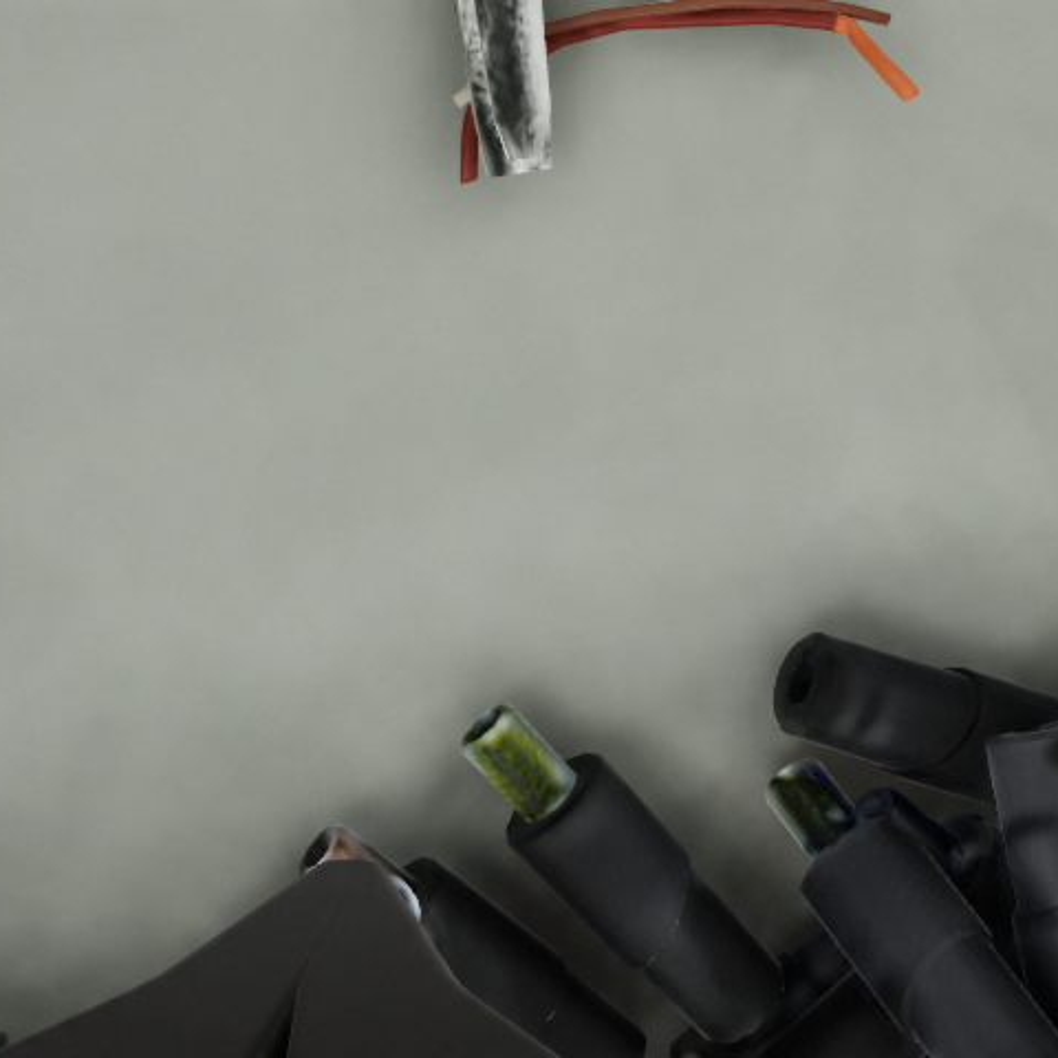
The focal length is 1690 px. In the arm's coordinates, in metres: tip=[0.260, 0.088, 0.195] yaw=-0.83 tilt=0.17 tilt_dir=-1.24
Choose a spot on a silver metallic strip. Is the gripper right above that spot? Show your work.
Silver metallic strip: pixel (512, 126)
Going straight down, the gripper lands at: (270, 409)
Offset right in the image ~ 0.027 m
Offset up in the image ~ 0.037 m
Image right, in the arm's axes = (cos(yaw), sin(yaw)) = (cos(-0.83), sin(-0.83)) = (0.675, -0.738)
Image up, in the arm's axes = (-sin(yaw), cos(yaw)) = (0.738, 0.675)
Move = offset right * image right + offset up * image up = 0.027 * (0.675, -0.738) + 0.037 * (0.738, 0.675) = (0.046, 0.005) m
Target = tip + move = (0.260, 0.088) + (0.046, 0.005) = (0.306, 0.093) m
Distance to move = sqrt(0.046**2 + 0.005**2) = 0.046 m
Lined up (within 0.02 m)? 0.046 >= 0.02, so no
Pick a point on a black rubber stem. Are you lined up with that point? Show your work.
Black rubber stem: pixel (962, 715)
Going straight down, the gripper lands at: (270, 409)
Offset right in the image ~ 0.090 m
Offset up in the image ~ -0.044 m
Image right, in the arm's axes = (cos(yaw), sin(yaw)) = (cos(-0.83), sin(-0.83)) = (0.675, -0.738)
Image up, in the arm's axes = (-sin(yaw), cos(yaw)) = (0.738, 0.675)
Move = offset right * image right + offset up * image up = 0.090 * (0.675, -0.738) + (-0.044) * (0.738, 0.675) = (0.028, -0.096) m
Target = tip + move = (0.260, 0.088) + (0.028, -0.096) = (0.288, -0.008) m
Distance to move = sqrt(0.028**2 + (-0.096)**2) = 0.100 m
Lined up (within 0.02 m)? 0.100 >= 0.02, so no
